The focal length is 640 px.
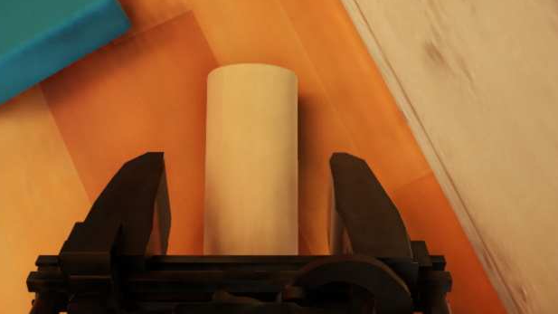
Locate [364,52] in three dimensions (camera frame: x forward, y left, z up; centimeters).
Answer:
(22.7, -3.0, 3.7)

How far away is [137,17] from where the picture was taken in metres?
0.230

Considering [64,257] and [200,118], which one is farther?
[200,118]

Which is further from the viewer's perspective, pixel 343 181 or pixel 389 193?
pixel 389 193

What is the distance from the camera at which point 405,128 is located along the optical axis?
0.730 ft

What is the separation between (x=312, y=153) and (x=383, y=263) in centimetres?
8.7

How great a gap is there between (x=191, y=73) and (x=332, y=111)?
0.051m

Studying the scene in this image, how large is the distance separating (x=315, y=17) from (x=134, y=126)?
2.93 inches

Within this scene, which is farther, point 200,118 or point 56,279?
point 200,118

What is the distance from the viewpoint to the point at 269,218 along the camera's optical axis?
18.9 centimetres

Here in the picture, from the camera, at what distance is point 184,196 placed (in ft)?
0.717

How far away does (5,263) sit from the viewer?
21.5 cm

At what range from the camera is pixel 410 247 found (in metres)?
0.146

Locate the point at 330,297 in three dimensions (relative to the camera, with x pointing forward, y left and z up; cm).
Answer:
(15.5, -1.2, -3.4)

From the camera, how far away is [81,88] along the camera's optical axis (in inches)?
8.87

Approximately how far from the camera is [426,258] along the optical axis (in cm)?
15.4

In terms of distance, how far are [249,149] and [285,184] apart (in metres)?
0.015
